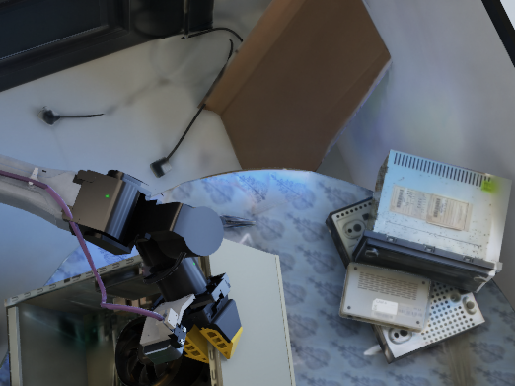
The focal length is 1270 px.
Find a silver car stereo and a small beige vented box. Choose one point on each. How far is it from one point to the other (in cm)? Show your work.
Silver car stereo: pixel (445, 210), depth ≈ 186.6 cm
Small beige vented box: pixel (370, 303), depth ≈ 188.7 cm
Difference in the image plane ≈ 17.6 cm
Depth difference = 188.7 - 186.6 = 2.1 cm
Total distance = √(difference in the image plane² + depth difference²) = √(17.6² + 2.1²) = 17.7 cm
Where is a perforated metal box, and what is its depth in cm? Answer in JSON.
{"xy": [443, 307], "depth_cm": 192.3}
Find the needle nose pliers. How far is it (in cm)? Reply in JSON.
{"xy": [226, 217], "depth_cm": 197.1}
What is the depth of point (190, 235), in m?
1.436
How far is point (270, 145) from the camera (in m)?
2.603
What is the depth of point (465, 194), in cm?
187.7
